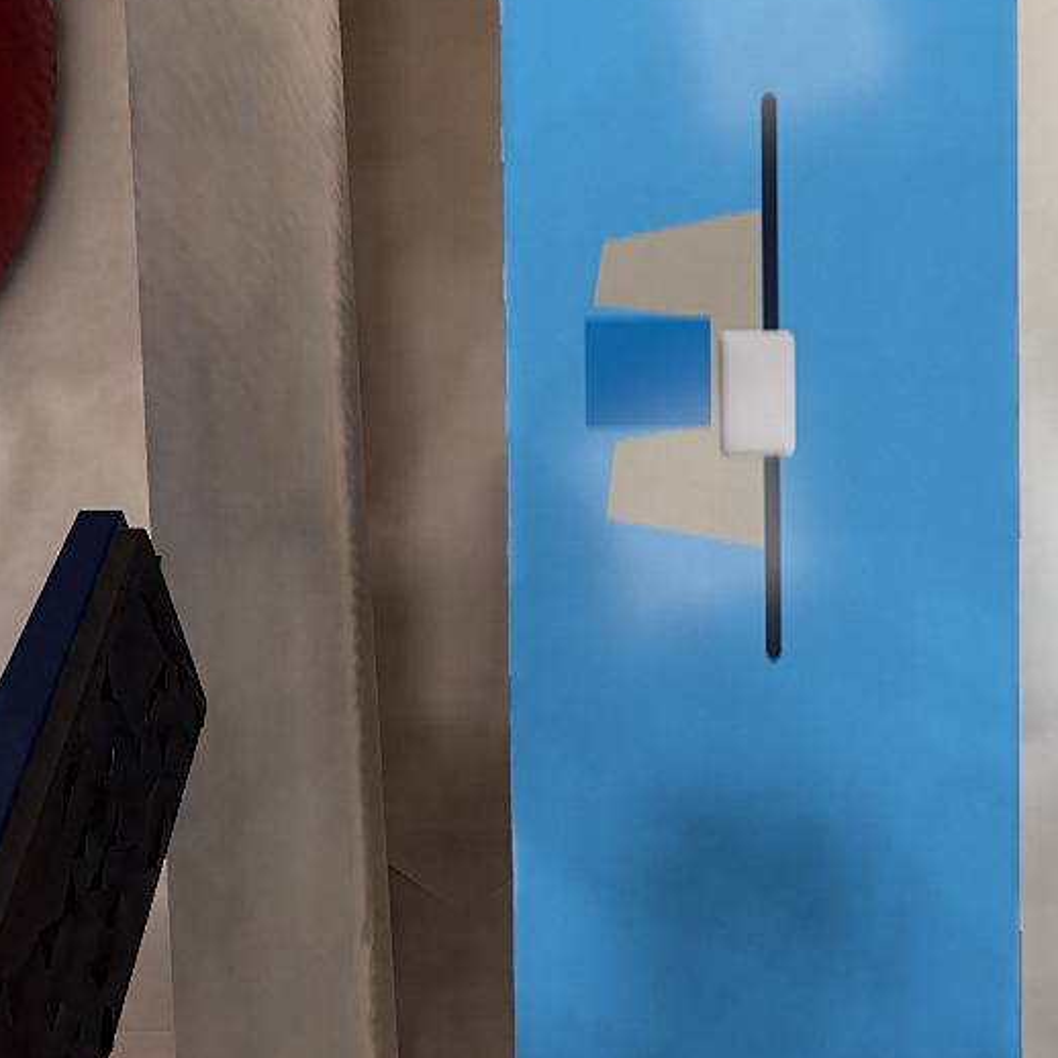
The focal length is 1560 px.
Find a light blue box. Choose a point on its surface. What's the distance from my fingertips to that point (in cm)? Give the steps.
Where the fingertips would meet: pixel (650, 619), depth ≈ 14.4 cm
Light blue box: pixel (666, 491), depth ≈ 17.0 cm
Forward = object depth - fingertip depth = 17.0 - 14.4 = 2.6 cm
Right of the fingertips ≈ 0.1 cm
Down from the fingertips ≈ -1.2 cm
Total distance = √(forward² + right² + down²) = √(2.6² + 0.1² + (-1.2)²) = 2.9 cm
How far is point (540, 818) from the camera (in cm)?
17.2
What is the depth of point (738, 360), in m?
0.17
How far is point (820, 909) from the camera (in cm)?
17.1
